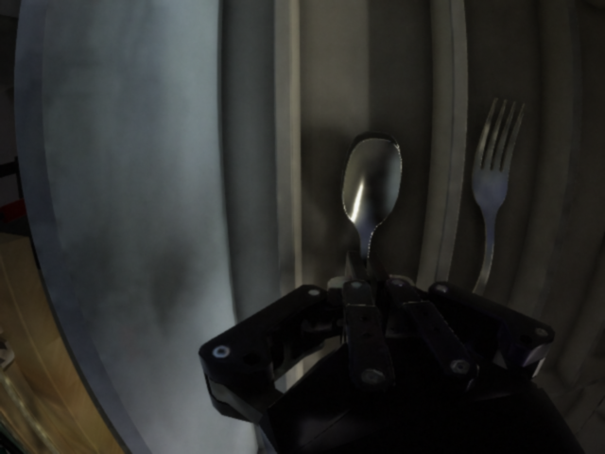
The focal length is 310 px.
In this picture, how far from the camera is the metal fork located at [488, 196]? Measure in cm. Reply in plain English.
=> 15.6cm from the camera.
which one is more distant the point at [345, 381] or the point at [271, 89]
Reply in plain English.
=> The farther one is the point at [271, 89].
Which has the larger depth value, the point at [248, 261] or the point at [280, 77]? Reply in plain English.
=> The point at [248, 261], I'd say.
